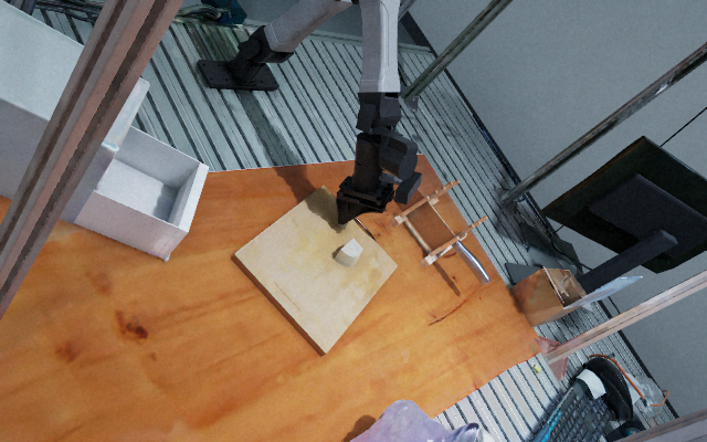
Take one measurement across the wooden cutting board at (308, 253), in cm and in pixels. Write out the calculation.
Physical size ≈ 24.0 cm
Edge pixels: (277, 220), (361, 311)
Size in pixels = √((361 − 277)² + (311 − 220)²) = 124 px
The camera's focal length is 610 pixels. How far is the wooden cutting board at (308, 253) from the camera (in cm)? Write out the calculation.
Depth = focal length × physical size / size in pixels = 610 × 24.0 / 124 = 118.1 cm
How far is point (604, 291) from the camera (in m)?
1.50
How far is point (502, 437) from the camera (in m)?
1.27
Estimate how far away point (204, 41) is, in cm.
139.2
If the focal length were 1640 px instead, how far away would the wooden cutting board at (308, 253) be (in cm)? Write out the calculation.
Depth = focal length × physical size / size in pixels = 1640 × 24.0 / 124 = 317.4 cm
